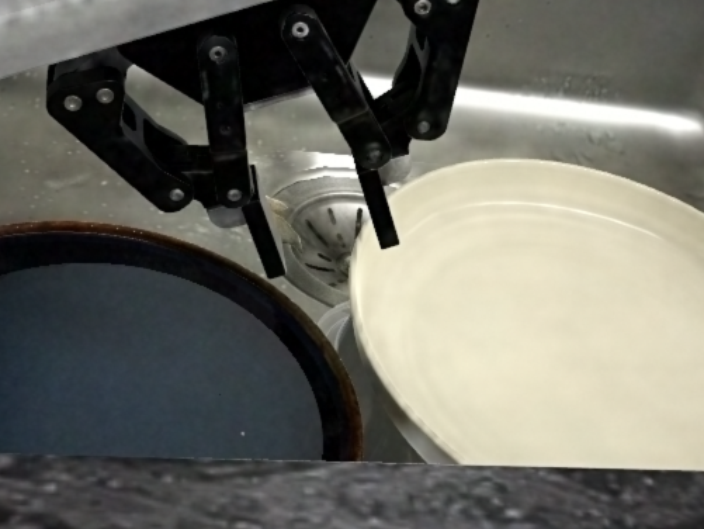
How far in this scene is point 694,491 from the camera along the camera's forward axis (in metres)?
0.350

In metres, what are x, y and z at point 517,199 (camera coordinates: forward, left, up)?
(0.570, -0.082, 0.032)

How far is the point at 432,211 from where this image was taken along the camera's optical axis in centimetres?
54.5

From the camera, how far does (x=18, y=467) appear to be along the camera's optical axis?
0.302 meters

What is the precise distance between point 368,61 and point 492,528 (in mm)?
433

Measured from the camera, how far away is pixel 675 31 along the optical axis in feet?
2.375

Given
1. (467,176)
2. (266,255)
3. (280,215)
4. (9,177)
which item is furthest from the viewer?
(280,215)

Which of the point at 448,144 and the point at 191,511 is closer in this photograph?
the point at 191,511

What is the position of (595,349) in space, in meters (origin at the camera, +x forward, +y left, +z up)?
(0.515, -0.108, -0.038)

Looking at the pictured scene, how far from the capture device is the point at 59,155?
623 millimetres

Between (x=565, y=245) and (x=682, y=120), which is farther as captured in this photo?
(x=682, y=120)

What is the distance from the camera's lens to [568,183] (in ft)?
1.881

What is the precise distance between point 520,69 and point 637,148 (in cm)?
9.5

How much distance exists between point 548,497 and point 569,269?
233mm

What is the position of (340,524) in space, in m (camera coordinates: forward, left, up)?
(0.312, 0.003, -0.069)

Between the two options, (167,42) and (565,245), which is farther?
(565,245)

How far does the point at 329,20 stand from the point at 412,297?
0.608 ft

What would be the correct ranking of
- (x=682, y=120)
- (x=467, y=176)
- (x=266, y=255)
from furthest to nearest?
(x=682, y=120), (x=467, y=176), (x=266, y=255)

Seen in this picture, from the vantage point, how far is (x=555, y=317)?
525 mm

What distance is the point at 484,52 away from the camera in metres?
0.714

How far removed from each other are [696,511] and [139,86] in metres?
0.433

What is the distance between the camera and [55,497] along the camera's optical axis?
0.298 metres

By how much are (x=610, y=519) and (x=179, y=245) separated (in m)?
0.289
